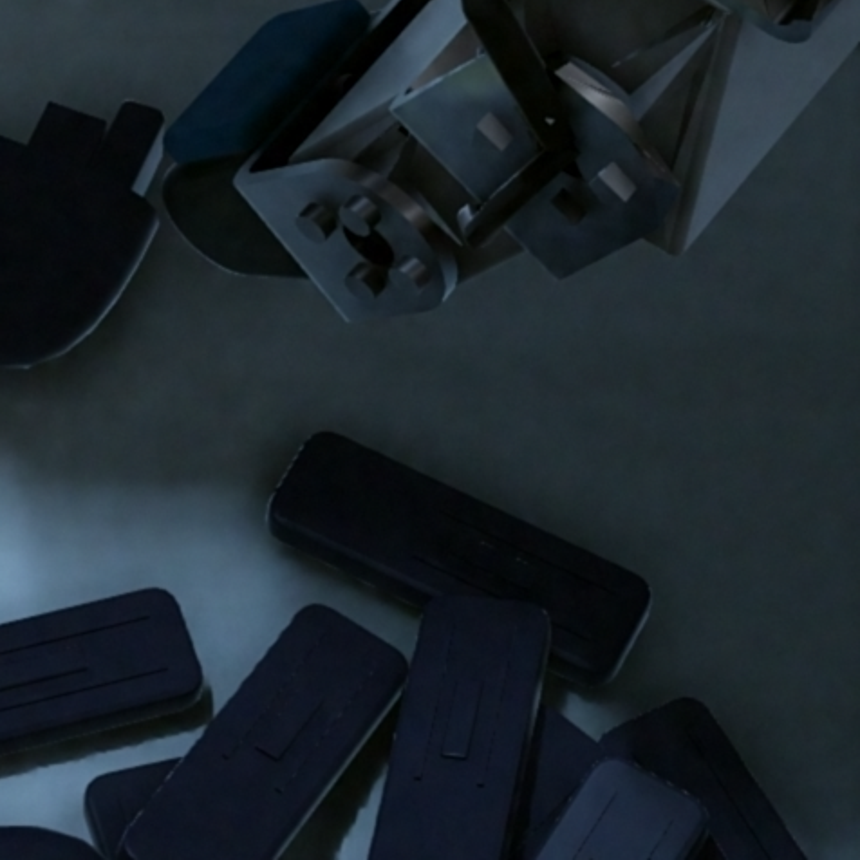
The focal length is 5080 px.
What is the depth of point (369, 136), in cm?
49.7
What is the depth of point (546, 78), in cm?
45.4
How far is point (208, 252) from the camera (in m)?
0.54
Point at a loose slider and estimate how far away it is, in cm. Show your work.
Location: (288, 734)
Edges: (213, 720), (319, 803)
Size in pixels = sqrt((319 - 213)^2 + (803 - 720)^2) = 135 px
Real size: about 1.4 cm
Depth = focal length * real size / size in pixels = 5080 * 1.4 / 135 = 52.7 cm
